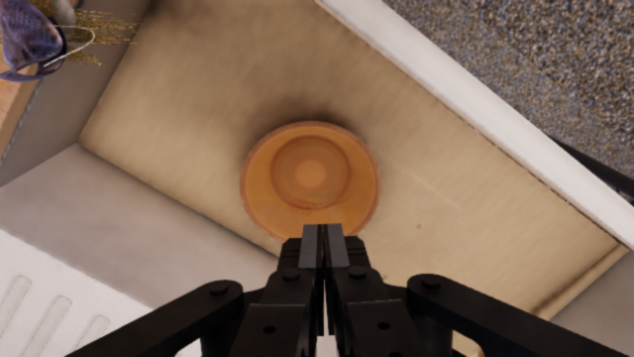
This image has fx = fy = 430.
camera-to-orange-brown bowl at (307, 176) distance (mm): 268
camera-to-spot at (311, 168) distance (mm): 266
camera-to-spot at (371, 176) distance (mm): 247
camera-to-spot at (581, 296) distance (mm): 291
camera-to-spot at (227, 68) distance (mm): 243
